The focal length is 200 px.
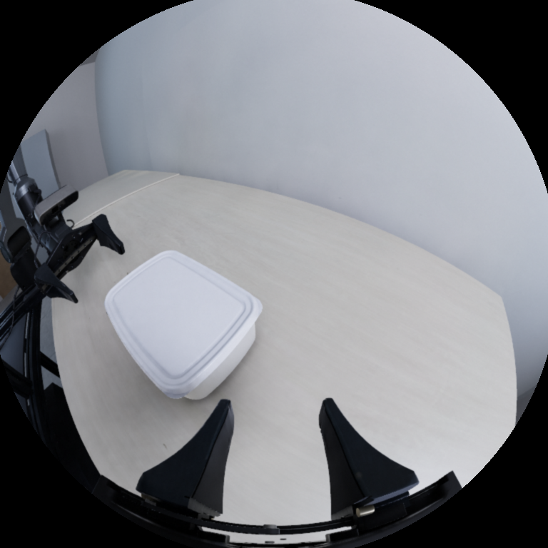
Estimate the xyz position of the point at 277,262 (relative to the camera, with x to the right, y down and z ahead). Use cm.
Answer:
(0.6, -1.9, 33.9)

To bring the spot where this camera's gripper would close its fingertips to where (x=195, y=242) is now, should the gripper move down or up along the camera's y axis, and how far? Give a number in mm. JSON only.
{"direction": "up", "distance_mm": 149}

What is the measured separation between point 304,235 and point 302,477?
402 mm

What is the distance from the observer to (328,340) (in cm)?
23.0

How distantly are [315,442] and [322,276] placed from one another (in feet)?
0.790

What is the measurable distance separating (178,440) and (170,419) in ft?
0.081

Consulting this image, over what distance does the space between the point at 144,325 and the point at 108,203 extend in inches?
33.54

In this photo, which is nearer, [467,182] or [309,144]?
[467,182]

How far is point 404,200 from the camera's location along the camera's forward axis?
14.46 inches

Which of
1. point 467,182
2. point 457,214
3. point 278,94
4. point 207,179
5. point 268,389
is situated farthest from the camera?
point 207,179

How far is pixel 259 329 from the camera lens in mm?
243

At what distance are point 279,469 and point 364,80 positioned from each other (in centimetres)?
65.1

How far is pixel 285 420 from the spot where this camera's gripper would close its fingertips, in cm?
9.0

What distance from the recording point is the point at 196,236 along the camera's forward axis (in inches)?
15.82

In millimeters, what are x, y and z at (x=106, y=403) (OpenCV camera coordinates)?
(-207, 160, 141)

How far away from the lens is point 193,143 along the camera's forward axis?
67.5 centimetres

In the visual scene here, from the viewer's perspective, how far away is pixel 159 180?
2.595 ft

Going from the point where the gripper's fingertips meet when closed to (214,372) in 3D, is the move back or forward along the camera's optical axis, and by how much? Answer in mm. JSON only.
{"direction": "forward", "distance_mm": 63}

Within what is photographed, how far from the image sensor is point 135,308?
183 mm

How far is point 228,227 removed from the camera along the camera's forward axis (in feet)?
1.408

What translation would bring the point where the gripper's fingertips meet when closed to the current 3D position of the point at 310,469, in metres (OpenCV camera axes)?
(0.034, 0.103, 0.021)

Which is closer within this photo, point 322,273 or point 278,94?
point 322,273

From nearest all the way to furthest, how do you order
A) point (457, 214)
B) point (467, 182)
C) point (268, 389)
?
point (268, 389)
point (467, 182)
point (457, 214)

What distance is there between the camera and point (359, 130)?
1.107 feet

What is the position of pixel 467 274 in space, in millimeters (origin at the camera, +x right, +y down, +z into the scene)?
(492, 1, 329)

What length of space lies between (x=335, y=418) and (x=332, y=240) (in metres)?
0.362

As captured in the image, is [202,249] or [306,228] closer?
[202,249]
